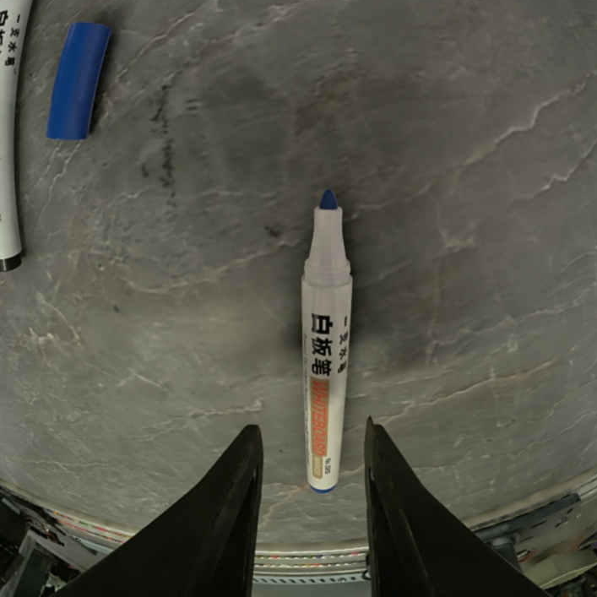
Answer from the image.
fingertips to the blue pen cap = 0.12 metres
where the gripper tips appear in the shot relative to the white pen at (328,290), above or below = below
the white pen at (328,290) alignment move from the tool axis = right 0.00 metres, then up 0.05 metres
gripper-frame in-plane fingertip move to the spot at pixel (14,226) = left 0.11 metres, then up 0.07 metres
